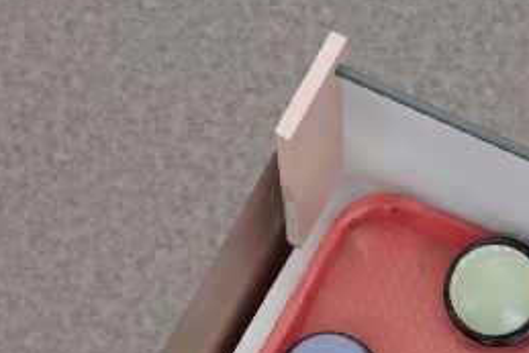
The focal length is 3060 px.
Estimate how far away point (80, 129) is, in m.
3.302
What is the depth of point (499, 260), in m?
2.436
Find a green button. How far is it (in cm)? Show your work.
Position in the image: (495, 311)
Endpoints: (497, 237), (497, 346)
Apparent span = 346 − 237 = 109 px
Physical span ≈ 8.9 cm
Depth = focal length × physical span / apparent span = 3060 × 8.9 / 109 = 249.9 cm
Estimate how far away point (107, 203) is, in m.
3.282
